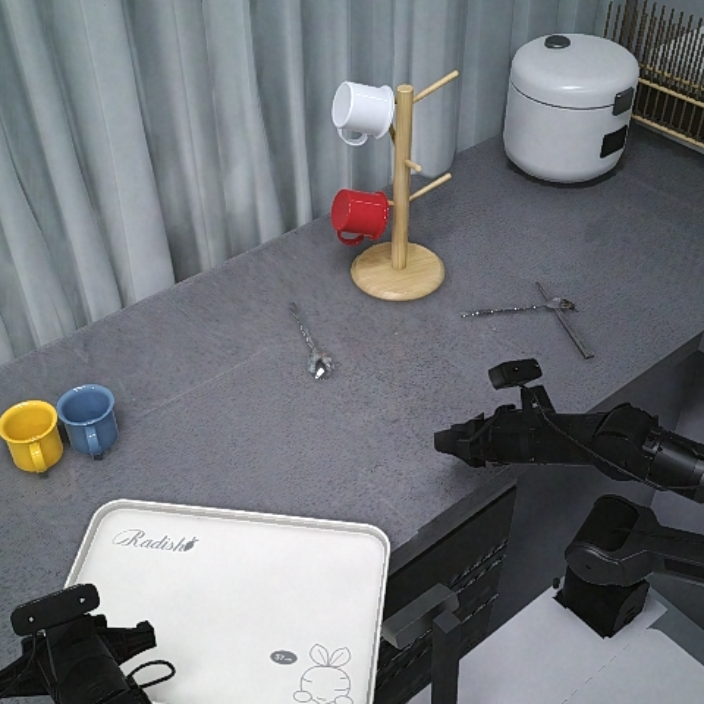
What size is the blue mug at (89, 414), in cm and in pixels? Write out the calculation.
Real span ≈ 9.4 cm
Edges: (76, 387), (106, 450)
Apparent span = sqrt((106 - 76)^2 + (450 - 387)^2) = 70 px
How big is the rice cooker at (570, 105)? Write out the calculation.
Real span ≈ 26.5 cm
Edges: (561, 181), (579, 33)
Apparent span = sqrt((579 - 561)^2 + (181 - 33)^2) = 149 px
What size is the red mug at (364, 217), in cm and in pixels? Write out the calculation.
Real span ≈ 8.8 cm
Edges: (331, 217), (388, 217)
Apparent span = 388 - 331 = 57 px
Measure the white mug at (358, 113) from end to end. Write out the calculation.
Real span ≈ 9.0 cm
Edges: (331, 111), (392, 117)
Apparent span = sqrt((392 - 331)^2 + (117 - 111)^2) = 61 px
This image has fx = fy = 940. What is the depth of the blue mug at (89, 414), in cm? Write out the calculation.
Depth = focal length * real span / apparent span = 940 * 9.4 / 70 = 126.2 cm
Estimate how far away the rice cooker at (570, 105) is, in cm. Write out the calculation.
Depth = focal length * real span / apparent span = 940 * 26.5 / 149 = 167.2 cm
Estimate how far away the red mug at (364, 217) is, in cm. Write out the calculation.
Depth = focal length * real span / apparent span = 940 * 8.8 / 57 = 145.1 cm
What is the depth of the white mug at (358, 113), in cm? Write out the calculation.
Depth = focal length * real span / apparent span = 940 * 9.0 / 61 = 138.7 cm
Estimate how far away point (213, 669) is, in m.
1.026
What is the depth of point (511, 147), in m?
1.718
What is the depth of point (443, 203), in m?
1.693
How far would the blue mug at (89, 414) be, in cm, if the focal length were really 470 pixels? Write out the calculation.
Depth = focal length * real span / apparent span = 470 * 9.4 / 70 = 63.1 cm
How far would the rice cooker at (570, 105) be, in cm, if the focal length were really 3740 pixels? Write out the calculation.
Depth = focal length * real span / apparent span = 3740 * 26.5 / 149 = 665.2 cm
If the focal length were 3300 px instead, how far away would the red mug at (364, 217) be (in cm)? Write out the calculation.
Depth = focal length * real span / apparent span = 3300 * 8.8 / 57 = 509.5 cm
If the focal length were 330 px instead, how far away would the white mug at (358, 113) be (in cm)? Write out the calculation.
Depth = focal length * real span / apparent span = 330 * 9.0 / 61 = 48.7 cm
